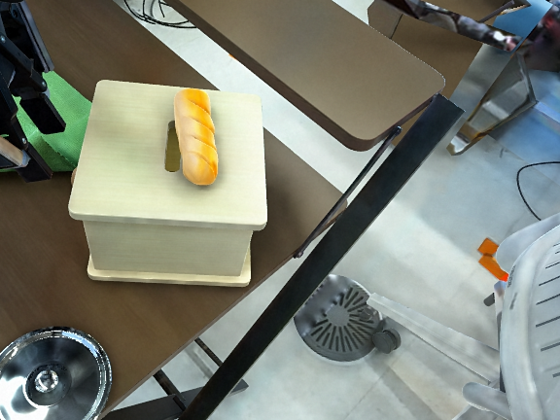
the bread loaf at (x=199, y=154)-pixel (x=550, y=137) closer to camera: The bread loaf at (x=199, y=154)
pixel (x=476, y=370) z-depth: 108.9 centimetres
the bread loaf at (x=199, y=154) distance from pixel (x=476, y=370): 94.8 centimetres
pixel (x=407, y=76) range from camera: 49.5 centimetres
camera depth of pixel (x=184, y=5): 49.5 centimetres
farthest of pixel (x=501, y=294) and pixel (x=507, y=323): Pixel (x=501, y=294)
